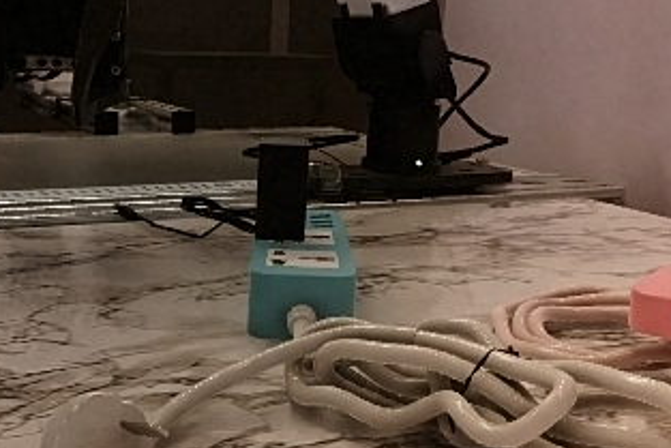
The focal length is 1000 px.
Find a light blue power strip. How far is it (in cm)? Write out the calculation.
Position in the image: (301, 271)
Opposite edges: (249, 275), (355, 275)
Size in the image = 355 - 249 = 106 px
Real size ≈ 4.8 cm
Distance = focal length × real size / size in the image = 1000 × 4.8 / 106 = 45.3 cm
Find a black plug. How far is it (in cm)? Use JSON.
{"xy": [288, 159], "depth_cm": 49.9}
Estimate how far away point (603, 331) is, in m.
0.48
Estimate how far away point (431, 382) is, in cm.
34.6
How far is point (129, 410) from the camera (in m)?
0.29
